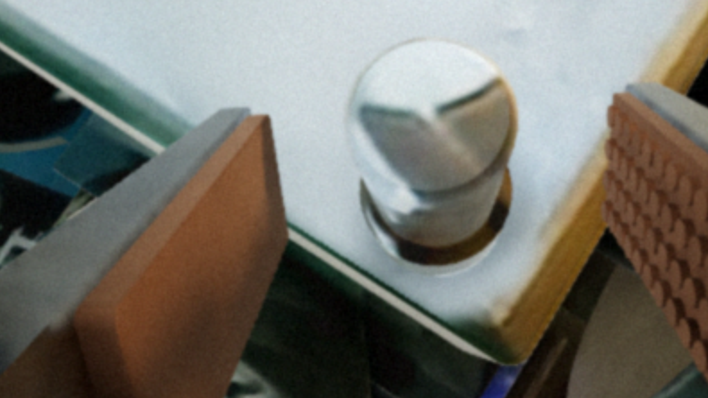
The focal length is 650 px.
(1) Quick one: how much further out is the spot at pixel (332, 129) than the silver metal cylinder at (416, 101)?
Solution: 6.6 cm
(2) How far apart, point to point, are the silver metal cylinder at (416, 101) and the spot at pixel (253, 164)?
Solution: 2.2 cm
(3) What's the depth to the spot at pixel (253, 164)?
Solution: 8.5 cm
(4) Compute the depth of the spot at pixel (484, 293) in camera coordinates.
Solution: 13.5 cm
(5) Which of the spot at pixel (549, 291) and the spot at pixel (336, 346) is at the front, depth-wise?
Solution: the spot at pixel (549, 291)
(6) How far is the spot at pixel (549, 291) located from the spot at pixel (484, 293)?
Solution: 1.4 cm
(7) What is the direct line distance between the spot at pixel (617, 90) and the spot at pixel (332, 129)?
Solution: 6.4 cm
